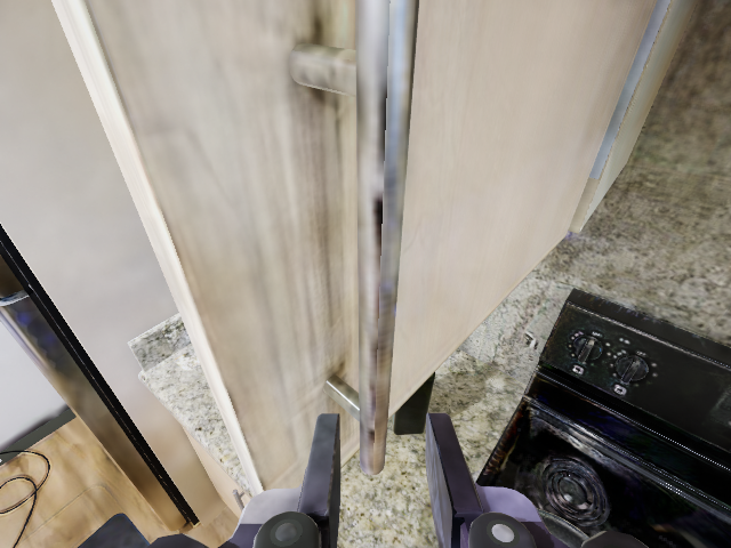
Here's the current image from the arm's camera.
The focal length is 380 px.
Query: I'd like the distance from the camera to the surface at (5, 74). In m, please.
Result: 0.598
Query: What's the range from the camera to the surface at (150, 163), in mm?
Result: 77
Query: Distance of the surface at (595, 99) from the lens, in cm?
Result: 29.1
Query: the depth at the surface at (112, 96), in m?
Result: 0.071
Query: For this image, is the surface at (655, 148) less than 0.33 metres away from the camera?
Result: No.
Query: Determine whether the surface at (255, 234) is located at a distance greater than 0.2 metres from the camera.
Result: No.
